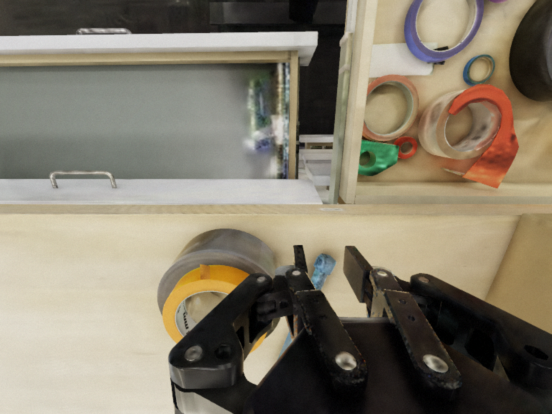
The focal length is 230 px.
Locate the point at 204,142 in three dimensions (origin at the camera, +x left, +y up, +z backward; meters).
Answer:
(0.144, 0.130, -0.459)

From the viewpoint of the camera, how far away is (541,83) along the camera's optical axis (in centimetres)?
30.3

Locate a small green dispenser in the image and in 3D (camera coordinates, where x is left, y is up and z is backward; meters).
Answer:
(387,153), at (-0.172, 0.082, -0.350)

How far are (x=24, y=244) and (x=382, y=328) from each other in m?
0.397

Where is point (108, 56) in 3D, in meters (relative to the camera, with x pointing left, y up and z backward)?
(0.290, 0.260, -0.394)

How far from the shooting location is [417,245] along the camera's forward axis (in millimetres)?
263

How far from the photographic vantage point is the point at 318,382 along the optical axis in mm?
65

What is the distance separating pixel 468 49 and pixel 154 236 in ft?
1.618

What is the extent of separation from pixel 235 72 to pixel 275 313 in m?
0.429

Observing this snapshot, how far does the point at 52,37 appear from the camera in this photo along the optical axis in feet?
1.209

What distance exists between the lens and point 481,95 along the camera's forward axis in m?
0.293

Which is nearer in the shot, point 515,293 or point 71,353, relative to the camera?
point 515,293

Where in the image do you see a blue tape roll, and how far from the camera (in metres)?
(412,21), 0.297 metres

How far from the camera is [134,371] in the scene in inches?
13.81

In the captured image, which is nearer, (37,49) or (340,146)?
(340,146)

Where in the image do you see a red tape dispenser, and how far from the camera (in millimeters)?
(490, 139), 310 millimeters

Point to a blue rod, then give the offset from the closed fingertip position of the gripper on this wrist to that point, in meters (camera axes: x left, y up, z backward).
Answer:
[318, 277], offset (-0.015, -0.044, -0.094)

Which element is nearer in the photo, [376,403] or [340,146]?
[376,403]

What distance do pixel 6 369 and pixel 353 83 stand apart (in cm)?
67.0

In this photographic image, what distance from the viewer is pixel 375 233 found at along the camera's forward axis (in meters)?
0.260

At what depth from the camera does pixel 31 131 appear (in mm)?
462
